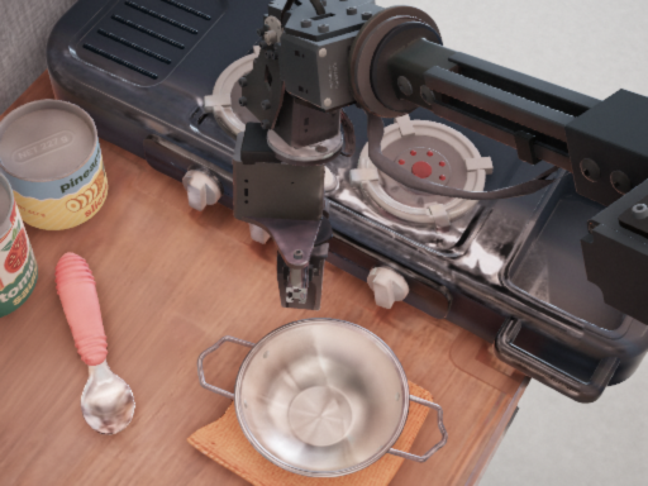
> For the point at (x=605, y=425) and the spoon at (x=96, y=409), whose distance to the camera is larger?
the point at (x=605, y=425)
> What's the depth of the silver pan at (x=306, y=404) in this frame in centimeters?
66.3cm
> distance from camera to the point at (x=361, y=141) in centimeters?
72.9cm
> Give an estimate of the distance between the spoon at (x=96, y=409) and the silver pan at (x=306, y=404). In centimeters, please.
12.5cm
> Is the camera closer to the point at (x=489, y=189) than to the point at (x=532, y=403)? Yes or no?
yes
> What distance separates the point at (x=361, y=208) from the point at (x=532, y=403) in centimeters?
79.4cm
